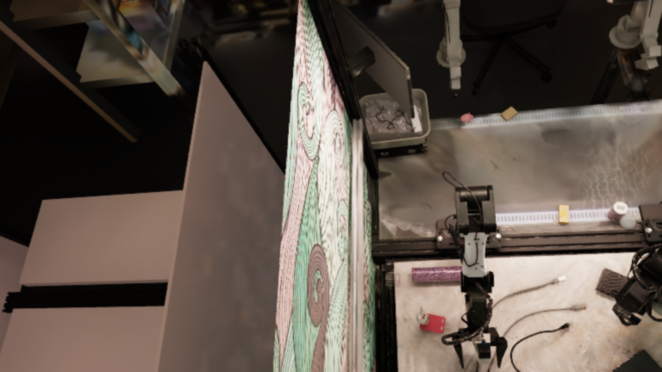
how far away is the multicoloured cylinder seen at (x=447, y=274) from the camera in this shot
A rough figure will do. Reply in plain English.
154 cm from the camera.
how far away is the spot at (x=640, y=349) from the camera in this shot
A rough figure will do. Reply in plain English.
139 cm from the camera.
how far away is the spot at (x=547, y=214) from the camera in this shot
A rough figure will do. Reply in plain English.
159 cm from the camera.
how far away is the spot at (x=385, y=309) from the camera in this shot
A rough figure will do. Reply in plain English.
163 cm from the camera.
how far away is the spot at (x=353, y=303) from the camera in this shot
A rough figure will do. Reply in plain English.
120 cm from the camera.
